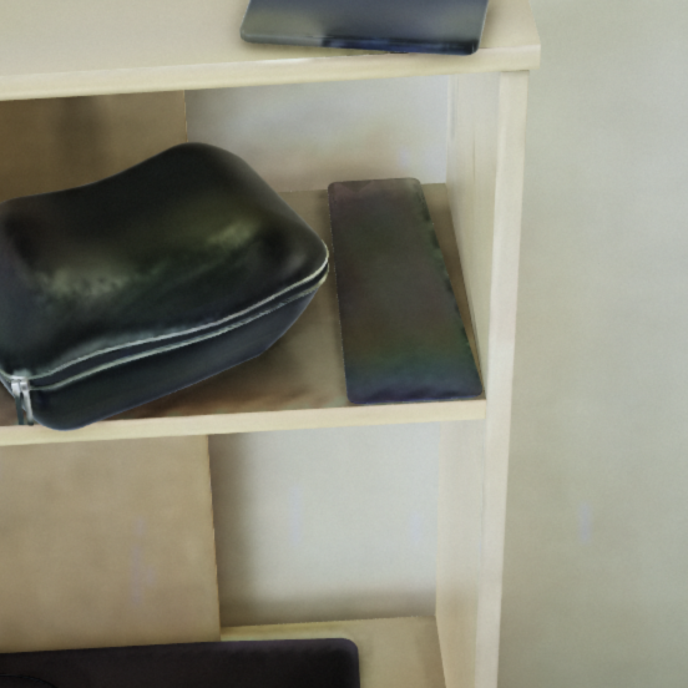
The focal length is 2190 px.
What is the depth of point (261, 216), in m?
1.441
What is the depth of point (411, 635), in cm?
194.3
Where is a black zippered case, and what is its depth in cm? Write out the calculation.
Pixel: (138, 284)
Opposite edges: (98, 180), (181, 388)
Apparent span = √((181 - 98)² + (388 - 180)²) = 224 px
Real span ≈ 15.2 cm
Depth = focal length · real span / apparent span = 2190 · 15.2 / 224 = 148.6 cm
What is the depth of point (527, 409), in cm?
186.0
